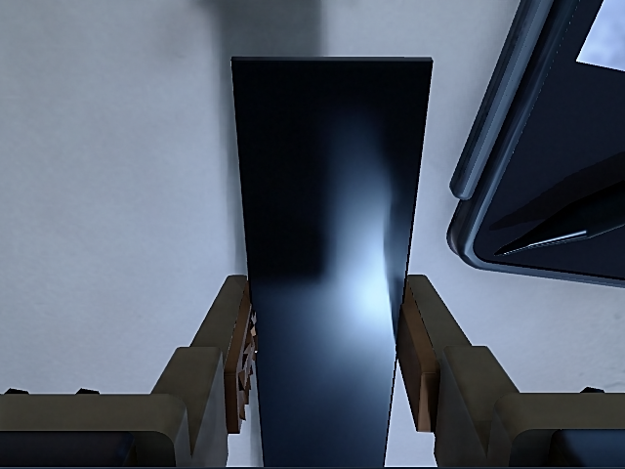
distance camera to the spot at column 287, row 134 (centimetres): 9.0
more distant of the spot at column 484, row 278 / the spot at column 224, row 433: spot at column 484, row 278
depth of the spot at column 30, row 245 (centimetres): 19.0
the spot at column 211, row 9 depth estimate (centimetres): 15.2
